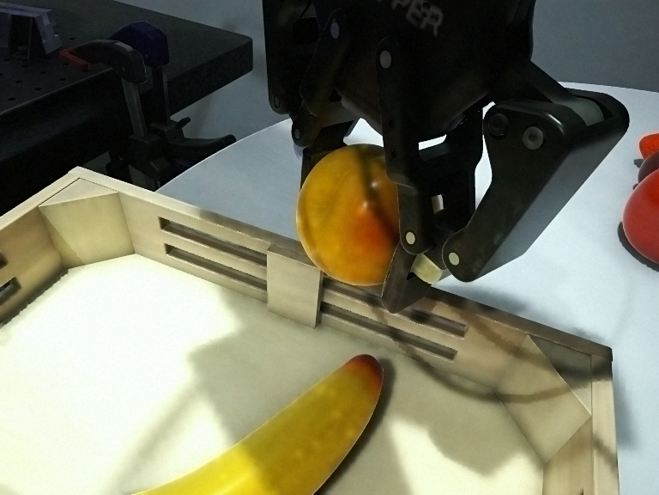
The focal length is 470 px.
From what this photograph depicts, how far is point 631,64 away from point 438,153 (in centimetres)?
108.5

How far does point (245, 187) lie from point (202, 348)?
6.04 inches

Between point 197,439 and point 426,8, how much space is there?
19.6 cm

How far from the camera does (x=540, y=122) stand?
0.10 meters

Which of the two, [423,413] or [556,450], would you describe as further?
[423,413]

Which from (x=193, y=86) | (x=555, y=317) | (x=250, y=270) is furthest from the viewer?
(x=193, y=86)

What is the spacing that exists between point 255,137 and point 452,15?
324 millimetres

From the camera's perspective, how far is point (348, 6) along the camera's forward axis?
14.8 centimetres

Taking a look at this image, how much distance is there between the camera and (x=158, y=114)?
473mm

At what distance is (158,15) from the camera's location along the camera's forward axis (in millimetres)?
623

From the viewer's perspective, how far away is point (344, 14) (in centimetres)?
14.3

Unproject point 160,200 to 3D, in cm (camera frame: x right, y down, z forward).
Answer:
(-9.4, -2.6, 26.0)

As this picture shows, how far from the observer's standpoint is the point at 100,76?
0.45 m

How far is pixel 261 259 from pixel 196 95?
0.34m

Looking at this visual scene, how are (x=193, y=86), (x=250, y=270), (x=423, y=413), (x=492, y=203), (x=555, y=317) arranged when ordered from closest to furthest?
(x=492, y=203)
(x=423, y=413)
(x=250, y=270)
(x=555, y=317)
(x=193, y=86)

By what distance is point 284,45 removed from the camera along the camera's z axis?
0.19 meters

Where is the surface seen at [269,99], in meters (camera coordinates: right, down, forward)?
(-0.027, -0.066, 0.207)

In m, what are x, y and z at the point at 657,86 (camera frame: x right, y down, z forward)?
(0.692, -0.339, 0.980)

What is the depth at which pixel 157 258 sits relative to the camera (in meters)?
0.29

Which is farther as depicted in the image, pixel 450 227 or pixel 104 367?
pixel 104 367

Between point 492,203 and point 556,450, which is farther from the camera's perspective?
point 556,450

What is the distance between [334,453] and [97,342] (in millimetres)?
142

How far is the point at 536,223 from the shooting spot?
0.13 metres
